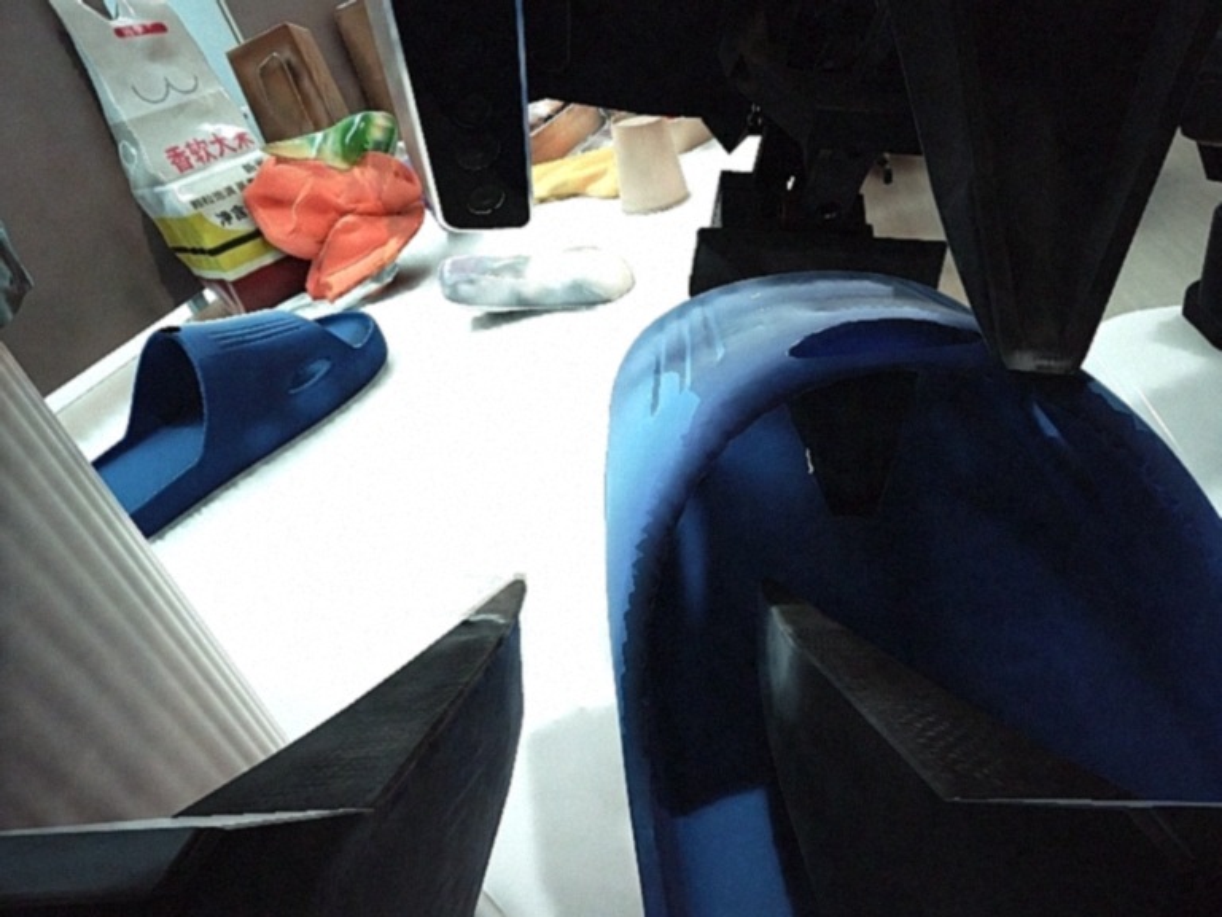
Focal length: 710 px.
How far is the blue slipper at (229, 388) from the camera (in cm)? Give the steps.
Real size ≈ 9.9 cm
Opposite edges: (185, 323), (273, 451)
Size in pixels = √((273 − 185)² + (451 − 323)²) = 155 px
Depth = focal length × real size ÷ size in pixels = 710 × 9.9 ÷ 155 = 45.3 cm
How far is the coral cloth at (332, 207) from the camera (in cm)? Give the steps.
Real size ≈ 15.6 cm
Opposite edges: (277, 246), (400, 161)
Size in pixels = √((400 − 277)² + (246 − 161)²) = 150 px
Depth = focal length × real size ÷ size in pixels = 710 × 15.6 ÷ 150 = 73.8 cm
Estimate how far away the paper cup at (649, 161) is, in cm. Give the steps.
Real size ≈ 6.3 cm
Opposite edges: (616, 165), (679, 158)
Size in pixels = √((679 − 616)² + (165 − 158)²) = 63 px
Depth = focal length × real size ÷ size in pixels = 710 × 6.3 ÷ 63 = 71.0 cm
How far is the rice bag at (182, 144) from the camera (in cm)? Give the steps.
Real size ≈ 13.4 cm
Opposite edges: (124, 170), (245, 117)
Size in pixels = √((245 − 124)² + (170 − 117)²) = 132 px
Depth = focal length × real size ÷ size in pixels = 710 × 13.4 ÷ 132 = 72.1 cm
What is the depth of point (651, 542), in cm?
9.2
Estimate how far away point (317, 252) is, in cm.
73.3
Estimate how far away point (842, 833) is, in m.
0.076
